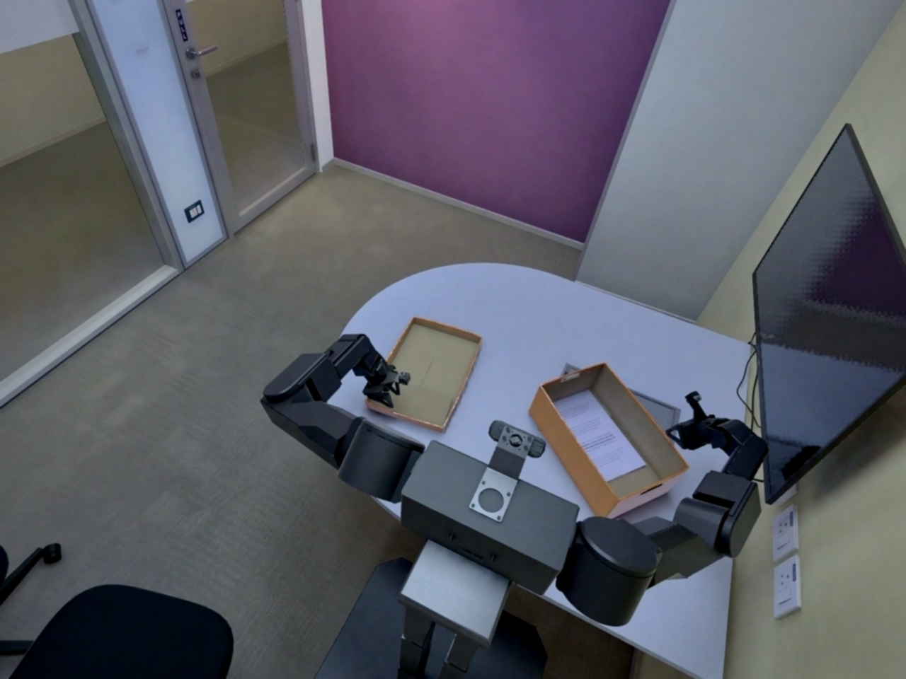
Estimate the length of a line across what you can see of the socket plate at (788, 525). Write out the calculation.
Actual span ≈ 11.3 cm
Edges: (785, 509), (785, 557)
Span in the image = 557 − 509 = 48 px
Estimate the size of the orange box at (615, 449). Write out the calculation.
Actual span ≈ 41.5 cm
Edges: (566, 374), (648, 500)
Span in the image = √((648 − 566)² + (500 − 374)²) = 150 px
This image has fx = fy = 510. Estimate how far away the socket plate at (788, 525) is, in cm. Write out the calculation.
Depth = focal length × actual span ÷ span in the image = 510 × 11.3 ÷ 48 = 120.1 cm
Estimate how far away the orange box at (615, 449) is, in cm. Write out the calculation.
Depth = focal length × actual span ÷ span in the image = 510 × 41.5 ÷ 150 = 141.1 cm
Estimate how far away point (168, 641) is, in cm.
130.7
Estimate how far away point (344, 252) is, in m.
3.208
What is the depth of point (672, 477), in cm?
133.5
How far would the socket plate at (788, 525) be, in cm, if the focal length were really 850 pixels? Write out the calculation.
Depth = focal length × actual span ÷ span in the image = 850 × 11.3 ÷ 48 = 200.1 cm
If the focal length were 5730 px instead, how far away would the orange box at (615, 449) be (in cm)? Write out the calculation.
Depth = focal length × actual span ÷ span in the image = 5730 × 41.5 ÷ 150 = 1585.3 cm
